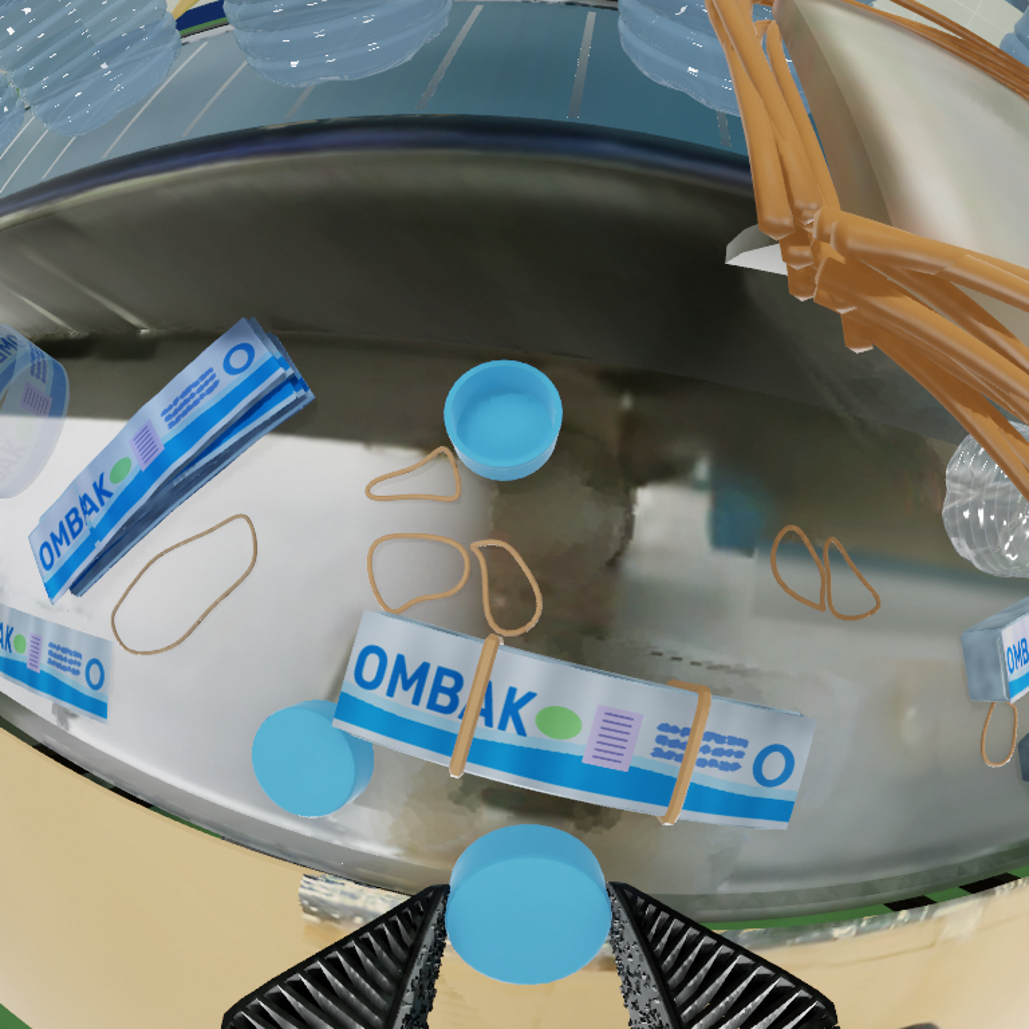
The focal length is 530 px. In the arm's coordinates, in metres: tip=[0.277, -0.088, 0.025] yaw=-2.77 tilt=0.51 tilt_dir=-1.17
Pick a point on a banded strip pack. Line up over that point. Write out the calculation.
Banded strip pack: at (734, 749)
Where the gripper would land: (526, 822)
Offset right in the image ≈ 0.049 m
Offset up in the image ≈ 0.027 m
Image right, in the arm's axes = (cos(yaw), sin(yaw)) = (cos(-2.77), sin(-2.77)) = (-0.932, -0.363)
Image up, in the arm's axes = (-sin(yaw), cos(yaw)) = (0.363, -0.932)
Move = offset right * image right + offset up * image up = 0.049 * (-0.932, -0.363) + 0.027 * (0.363, -0.932) = (-0.036, -0.043) m
Target = tip + move = (0.277, -0.088) + (-0.036, -0.043) = (0.241, -0.131) m
Distance to move = sqrt((-0.036)^2 + (-0.043)^2) = 0.056 m
Already lined up (within 0.02 m)? 0.056 >= 0.02, so no
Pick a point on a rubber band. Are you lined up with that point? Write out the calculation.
Rubber band: at (370, 563)
Where the gripper would land: (526, 822)
Offset right in the image ≈ -0.047 m
Offset up in the image ≈ 0.076 m
Image right, in the arm's axes = (cos(yaw), sin(yaw)) = (cos(-2.77), sin(-2.77)) = (-0.932, -0.363)
Image up, in the arm's axes = (-sin(yaw), cos(yaw)) = (0.363, -0.932)
Move = offset right * image right + offset up * image up = -0.047 * (-0.932, -0.363) + 0.076 * (0.363, -0.932) = (0.071, -0.054) m
Target = tip + move = (0.277, -0.088) + (0.071, -0.054) = (0.348, -0.142) m
Distance to move = sqrt(0.071^2 + (-0.054)^2) = 0.089 m
Lined up (within 0.02 m)? 0.089 >= 0.02, so no
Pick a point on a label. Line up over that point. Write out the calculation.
Label: at (48, 665)
Where the gripper would land: (526, 822)
Offset right in the image ≈ -0.183 m
Offset up in the image ≈ 0.032 m
Image right, in the arm's axes = (cos(yaw), sin(yaw)) = (cos(-2.77), sin(-2.77)) = (-0.932, -0.363)
Image up, in the arm's axes = (-sin(yaw), cos(yaw)) = (0.363, -0.932)
Move = offset right * image right + offset up * image up = -0.183 * (-0.932, -0.363) + 0.032 * (0.363, -0.932) = (0.182, 0.037) m
Target = tip + move = (0.277, -0.088) + (0.182, 0.037) = (0.459, -0.051) m
Distance to move = sqrt(0.182^2 + 0.037^2) = 0.186 m
Already lined up (within 0.02 m)? 0.186 >= 0.02, so no
